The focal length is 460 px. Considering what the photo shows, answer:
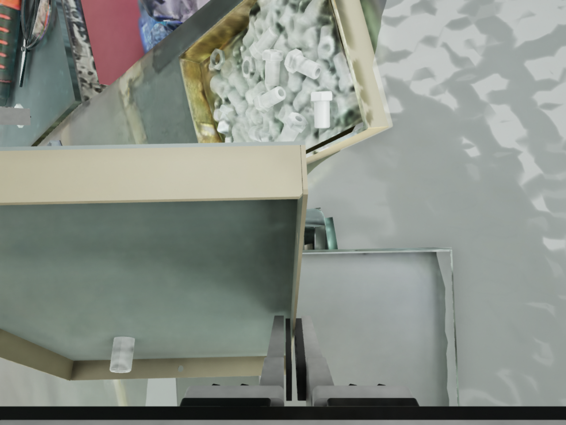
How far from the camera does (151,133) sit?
53.5cm

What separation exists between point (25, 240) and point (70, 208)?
0.092 ft

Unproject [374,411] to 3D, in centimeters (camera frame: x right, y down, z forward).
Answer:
(2.2, 4.7, 11.1)

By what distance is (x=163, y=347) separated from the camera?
0.28 m

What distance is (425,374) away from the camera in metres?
0.33

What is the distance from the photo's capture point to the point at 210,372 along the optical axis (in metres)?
0.30

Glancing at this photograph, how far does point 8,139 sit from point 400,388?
860 mm

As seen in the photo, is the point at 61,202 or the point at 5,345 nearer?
the point at 61,202

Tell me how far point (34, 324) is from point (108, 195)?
0.17 metres

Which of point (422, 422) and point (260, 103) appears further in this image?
point (260, 103)

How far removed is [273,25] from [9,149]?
0.971 feet

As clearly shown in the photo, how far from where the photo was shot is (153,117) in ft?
1.74

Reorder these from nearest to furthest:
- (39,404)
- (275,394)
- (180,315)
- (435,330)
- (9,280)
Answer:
(275,394) < (9,280) < (180,315) < (435,330) < (39,404)

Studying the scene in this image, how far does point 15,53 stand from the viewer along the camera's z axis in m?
0.75

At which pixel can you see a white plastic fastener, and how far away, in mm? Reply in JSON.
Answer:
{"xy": [321, 109], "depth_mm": 322}

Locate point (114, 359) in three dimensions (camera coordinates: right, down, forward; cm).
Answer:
(-8.9, 7.7, 24.5)

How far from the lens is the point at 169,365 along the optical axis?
306mm

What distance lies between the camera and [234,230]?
0.13 metres
